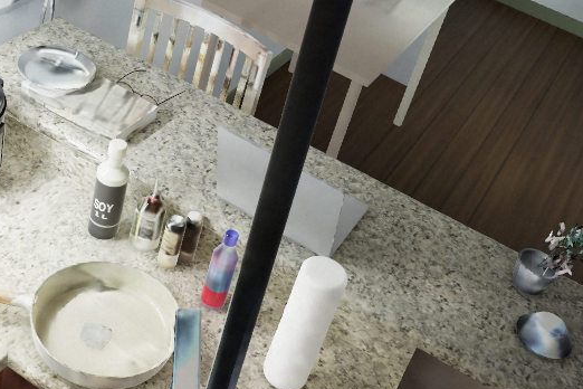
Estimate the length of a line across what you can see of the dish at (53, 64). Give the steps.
True span ≈ 18.7 cm
Edge pixels: (16, 65), (97, 73)
Span in pixels = sqrt((97 - 16)^2 + (73 - 65)^2) = 81 px
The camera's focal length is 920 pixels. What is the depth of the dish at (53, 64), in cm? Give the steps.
Distance = focal length * true span / span in pixels = 920 * 18.7 / 81 = 212.4 cm
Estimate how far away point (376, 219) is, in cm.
204.1
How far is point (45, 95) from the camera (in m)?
2.088
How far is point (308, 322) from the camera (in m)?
1.634
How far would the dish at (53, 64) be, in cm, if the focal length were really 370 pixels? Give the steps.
Distance = focal length * true span / span in pixels = 370 * 18.7 / 81 = 85.4 cm
